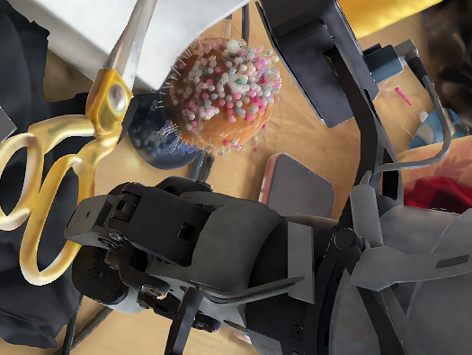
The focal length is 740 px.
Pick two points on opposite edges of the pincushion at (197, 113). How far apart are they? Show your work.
True size ≈ 11.6 cm
Edge pixels: (148, 163), (258, 54)
Apparent size = √((258 − 148)² + (163 − 54)²) = 155 px
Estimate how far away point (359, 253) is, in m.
0.205
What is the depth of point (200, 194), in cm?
29.2
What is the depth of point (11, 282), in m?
0.446
